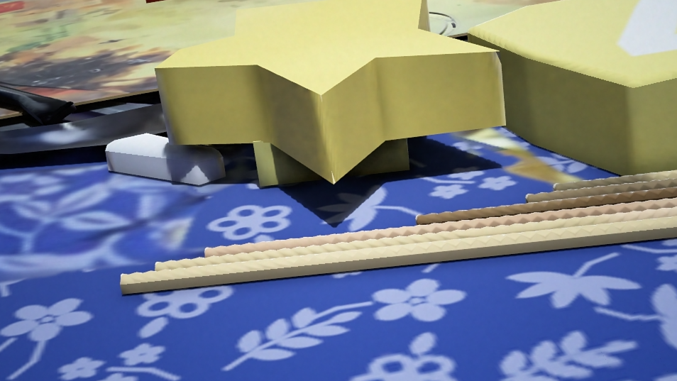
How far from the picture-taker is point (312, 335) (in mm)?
249

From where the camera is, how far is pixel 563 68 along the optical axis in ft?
1.00

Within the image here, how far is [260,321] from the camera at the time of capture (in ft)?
0.84

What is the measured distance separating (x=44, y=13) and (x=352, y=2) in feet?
0.65

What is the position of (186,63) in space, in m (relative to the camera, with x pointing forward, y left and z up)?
(0.317, 0.035, 0.030)

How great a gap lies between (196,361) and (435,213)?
66 millimetres

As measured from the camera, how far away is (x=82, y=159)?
358mm

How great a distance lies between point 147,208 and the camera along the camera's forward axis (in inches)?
12.57

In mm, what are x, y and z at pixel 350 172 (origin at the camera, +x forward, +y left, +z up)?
(319, -3, 4)

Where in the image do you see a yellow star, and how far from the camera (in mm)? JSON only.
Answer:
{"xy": [331, 83], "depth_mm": 286}

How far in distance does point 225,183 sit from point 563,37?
8.9 centimetres

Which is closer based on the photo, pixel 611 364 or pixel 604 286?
pixel 611 364

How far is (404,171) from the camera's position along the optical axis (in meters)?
0.32

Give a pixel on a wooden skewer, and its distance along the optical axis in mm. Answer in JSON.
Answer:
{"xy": [323, 265], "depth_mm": 272}

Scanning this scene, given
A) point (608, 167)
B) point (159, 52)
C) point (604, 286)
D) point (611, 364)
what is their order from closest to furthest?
point (611, 364), point (604, 286), point (608, 167), point (159, 52)

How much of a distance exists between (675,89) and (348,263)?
0.269 feet

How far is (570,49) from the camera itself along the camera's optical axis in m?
0.31

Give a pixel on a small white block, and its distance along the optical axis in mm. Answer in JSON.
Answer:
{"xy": [156, 154], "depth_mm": 334}

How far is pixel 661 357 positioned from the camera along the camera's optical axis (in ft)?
0.74

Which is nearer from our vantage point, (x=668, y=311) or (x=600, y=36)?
(x=668, y=311)
